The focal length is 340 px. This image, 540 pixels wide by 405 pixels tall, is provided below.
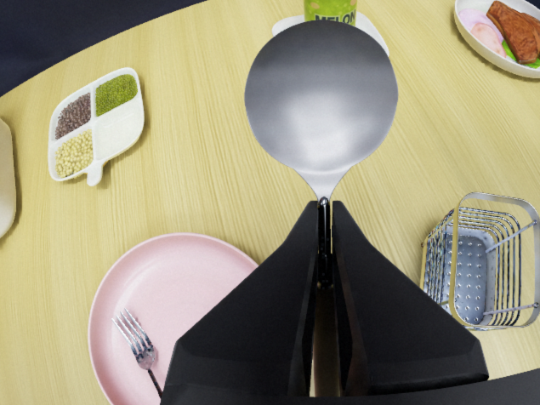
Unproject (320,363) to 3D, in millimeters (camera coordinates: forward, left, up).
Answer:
(124, -18, -65)

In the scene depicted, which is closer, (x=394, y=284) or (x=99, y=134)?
(x=394, y=284)

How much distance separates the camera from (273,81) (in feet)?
0.307

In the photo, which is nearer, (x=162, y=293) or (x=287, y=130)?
(x=287, y=130)

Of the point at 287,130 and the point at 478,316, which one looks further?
the point at 478,316

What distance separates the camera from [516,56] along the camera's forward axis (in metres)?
0.356

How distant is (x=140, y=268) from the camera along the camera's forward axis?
1.075 feet

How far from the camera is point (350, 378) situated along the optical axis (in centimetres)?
6.5

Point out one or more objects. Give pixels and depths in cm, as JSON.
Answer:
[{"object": "white oval plate", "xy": [475, 2], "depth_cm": 41.3}, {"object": "white divided tray", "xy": [121, 132], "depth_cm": 40.9}]

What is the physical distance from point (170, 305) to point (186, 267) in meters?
0.042

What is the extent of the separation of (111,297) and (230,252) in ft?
0.454

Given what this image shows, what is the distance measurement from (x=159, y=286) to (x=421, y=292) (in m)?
0.307

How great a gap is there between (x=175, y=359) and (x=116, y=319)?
1.045 feet

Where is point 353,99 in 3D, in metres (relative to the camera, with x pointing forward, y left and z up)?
(0.097, -0.025, 0.031)

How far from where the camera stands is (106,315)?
1.015 feet

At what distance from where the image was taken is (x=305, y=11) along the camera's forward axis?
0.338m

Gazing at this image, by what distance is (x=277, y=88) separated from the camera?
9.6 cm

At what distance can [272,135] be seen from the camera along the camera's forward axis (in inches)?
3.96
